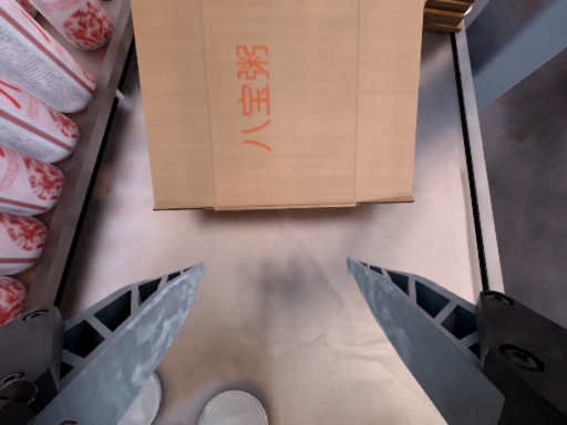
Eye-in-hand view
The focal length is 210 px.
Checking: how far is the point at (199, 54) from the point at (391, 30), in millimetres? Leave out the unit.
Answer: 177
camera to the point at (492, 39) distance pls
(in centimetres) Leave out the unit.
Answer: 35.4
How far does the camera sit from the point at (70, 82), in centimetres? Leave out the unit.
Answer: 23.8
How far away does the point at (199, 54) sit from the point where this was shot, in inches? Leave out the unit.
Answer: 7.3
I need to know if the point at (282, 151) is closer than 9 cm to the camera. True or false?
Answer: False.
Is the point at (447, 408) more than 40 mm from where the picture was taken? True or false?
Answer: True.
